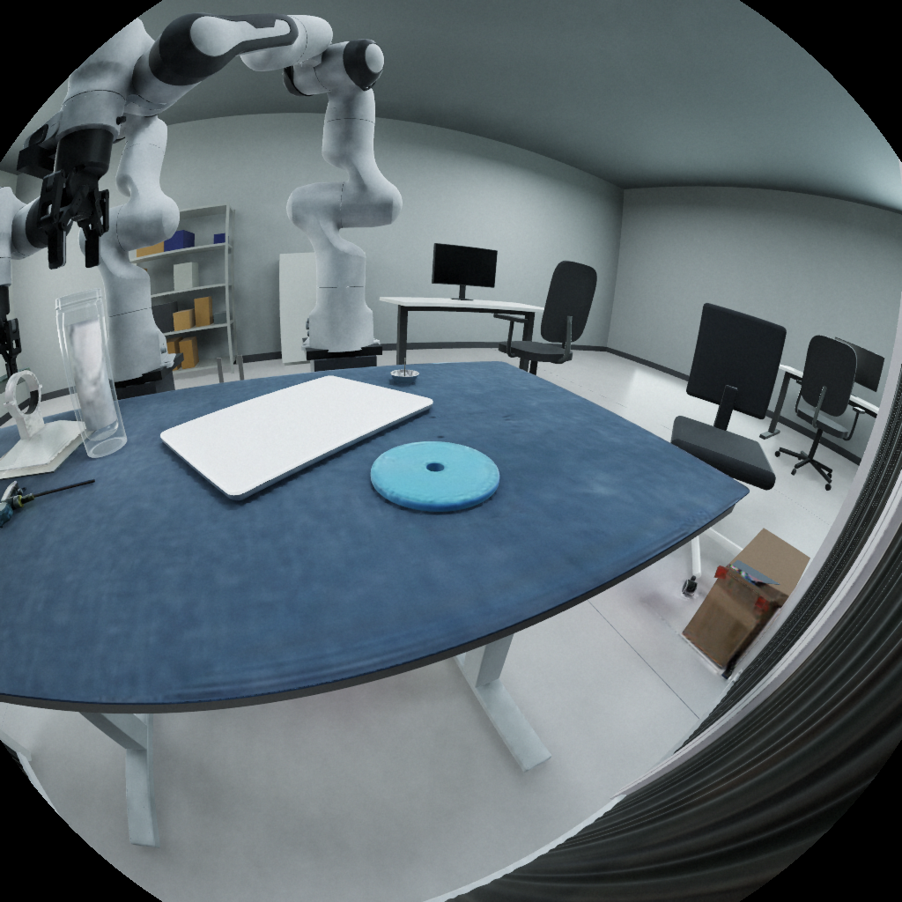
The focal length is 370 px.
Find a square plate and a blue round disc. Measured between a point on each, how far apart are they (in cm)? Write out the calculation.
Square plate: at (41, 439), depth ≈ 27.9 cm
Blue round disc: at (439, 490), depth ≈ 29.2 cm
Gap across the image ≈ 55.3 cm
Depth gap = 29.2 − 27.9 = 1.3 cm
Total distance = √(gap across the image² + depth gap²) = √(55.3² + 1.3²) = 55.3 cm
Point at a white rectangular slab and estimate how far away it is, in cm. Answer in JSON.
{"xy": [267, 439], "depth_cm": 34.1}
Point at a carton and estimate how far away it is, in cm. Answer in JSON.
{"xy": [754, 602], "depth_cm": 70.3}
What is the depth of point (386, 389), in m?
0.506
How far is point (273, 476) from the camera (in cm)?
28.6
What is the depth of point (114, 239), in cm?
43.3
